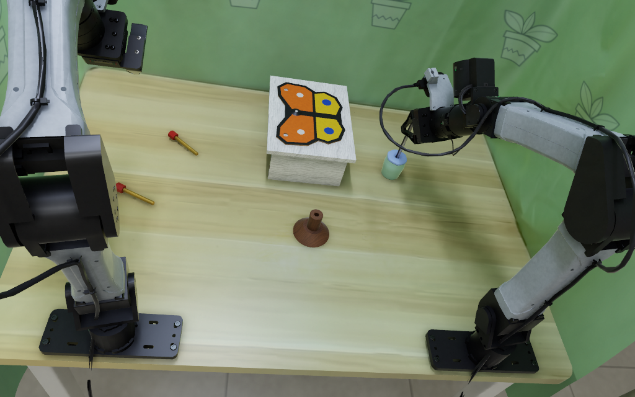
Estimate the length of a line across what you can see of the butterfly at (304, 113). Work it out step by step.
Actual size ≈ 12.7 cm
Endpoints: (284, 113), (340, 115)
Size in the image = √((340 - 284)² + (115 - 113)²) = 56 px
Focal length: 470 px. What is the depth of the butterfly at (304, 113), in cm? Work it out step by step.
Distance from the camera = focal length × actual size / size in the image = 470 × 12.7 / 56 = 106.6 cm
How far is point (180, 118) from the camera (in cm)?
108.8
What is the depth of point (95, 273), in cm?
53.0
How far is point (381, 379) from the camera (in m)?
1.543
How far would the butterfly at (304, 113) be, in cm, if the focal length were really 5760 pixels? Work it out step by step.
Distance from the camera = focal length × actual size / size in the image = 5760 × 12.7 / 56 = 1306.3 cm
